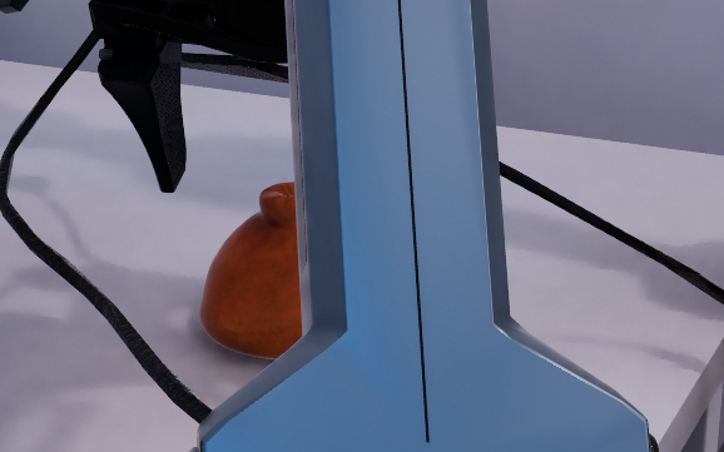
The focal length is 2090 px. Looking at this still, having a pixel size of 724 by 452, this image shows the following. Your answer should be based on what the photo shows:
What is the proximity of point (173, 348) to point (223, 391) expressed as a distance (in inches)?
2.07

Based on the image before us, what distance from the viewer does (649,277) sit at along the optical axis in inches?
41.24

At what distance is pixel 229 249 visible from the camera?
954 mm

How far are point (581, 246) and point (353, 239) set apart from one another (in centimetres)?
68.3

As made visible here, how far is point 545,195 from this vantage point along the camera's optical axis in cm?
93.4

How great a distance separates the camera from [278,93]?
1.397m

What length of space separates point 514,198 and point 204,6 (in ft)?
1.110

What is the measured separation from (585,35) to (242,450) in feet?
3.054

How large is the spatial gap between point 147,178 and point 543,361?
2.565 feet

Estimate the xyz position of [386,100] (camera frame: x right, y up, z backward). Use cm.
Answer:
(0.5, 2.5, -42.2)

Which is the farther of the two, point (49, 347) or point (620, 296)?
point (620, 296)

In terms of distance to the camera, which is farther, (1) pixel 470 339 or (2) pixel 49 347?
(2) pixel 49 347

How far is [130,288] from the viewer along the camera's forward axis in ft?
3.336

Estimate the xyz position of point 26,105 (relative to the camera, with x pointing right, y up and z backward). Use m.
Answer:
(-0.210, 0.075, -1.309)

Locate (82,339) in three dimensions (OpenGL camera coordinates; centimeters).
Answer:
(-12.8, -5.2, -95.5)

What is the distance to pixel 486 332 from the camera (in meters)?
0.414

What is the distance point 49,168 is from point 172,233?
13.1 cm

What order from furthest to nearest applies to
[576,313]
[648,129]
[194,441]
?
1. [648,129]
2. [576,313]
3. [194,441]

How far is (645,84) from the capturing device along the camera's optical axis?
1.301m

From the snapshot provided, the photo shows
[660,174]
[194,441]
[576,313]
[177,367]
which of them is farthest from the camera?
[660,174]

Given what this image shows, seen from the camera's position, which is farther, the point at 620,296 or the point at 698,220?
the point at 698,220

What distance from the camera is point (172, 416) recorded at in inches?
34.62

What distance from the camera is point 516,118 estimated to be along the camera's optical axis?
1.339m
